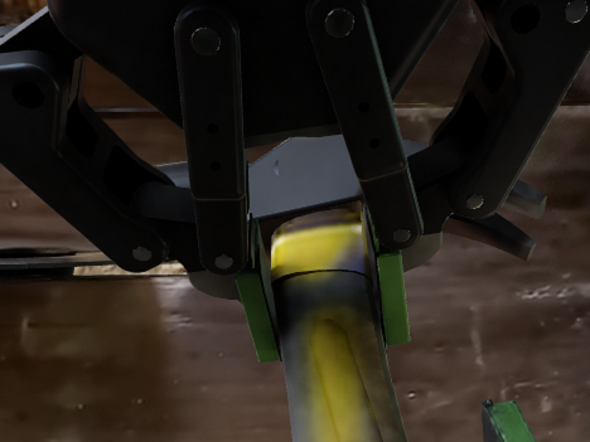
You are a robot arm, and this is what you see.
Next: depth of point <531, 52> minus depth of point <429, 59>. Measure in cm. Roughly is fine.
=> -21
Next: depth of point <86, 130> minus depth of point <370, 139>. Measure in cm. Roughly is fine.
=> 2
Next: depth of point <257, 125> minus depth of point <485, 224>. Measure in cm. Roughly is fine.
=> -7
